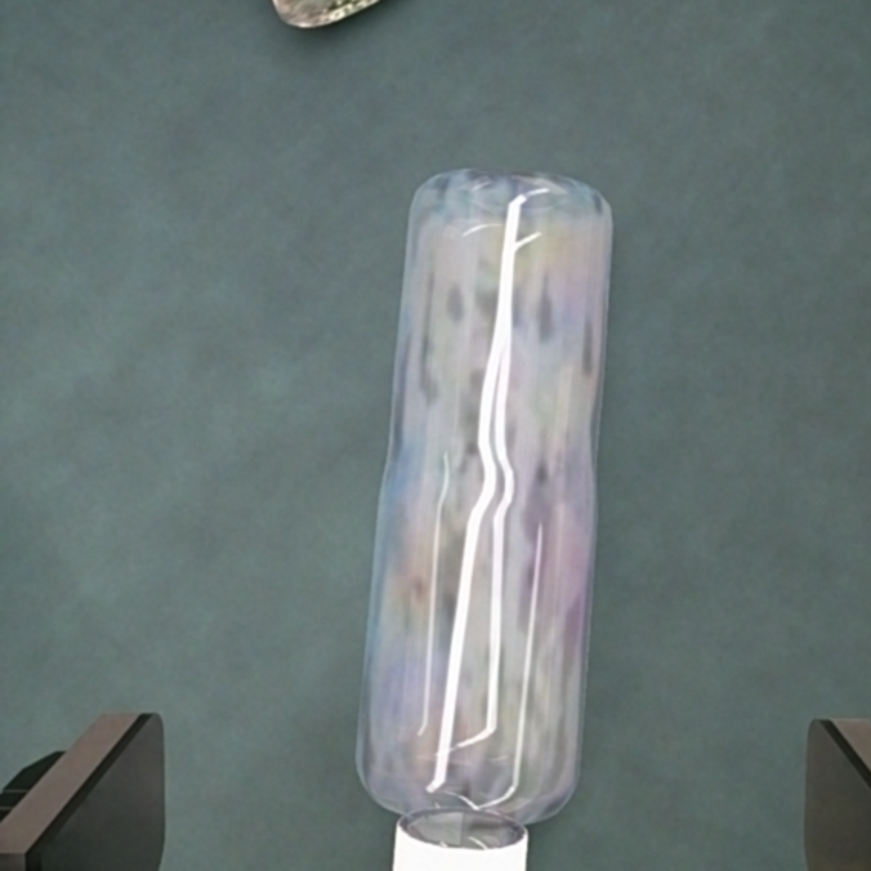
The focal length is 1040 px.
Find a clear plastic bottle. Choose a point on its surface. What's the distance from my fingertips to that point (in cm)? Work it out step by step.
Where the fingertips would meet: at (485, 764), depth ≈ 14.5 cm
Clear plastic bottle: at (436, 756), depth ≈ 24.0 cm
Ahead = object depth - fingertip depth = 24.0 - 14.5 = 9.5 cm
Right of the fingertips ≈ -1.2 cm
Down from the fingertips ≈ 3.4 cm
Distance = √(ahead² + right² + down²) = √(9.5² + (-1.2)² + 3.4²) = 10.2 cm
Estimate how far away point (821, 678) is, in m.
0.30
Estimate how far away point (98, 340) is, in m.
0.30
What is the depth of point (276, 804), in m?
0.29
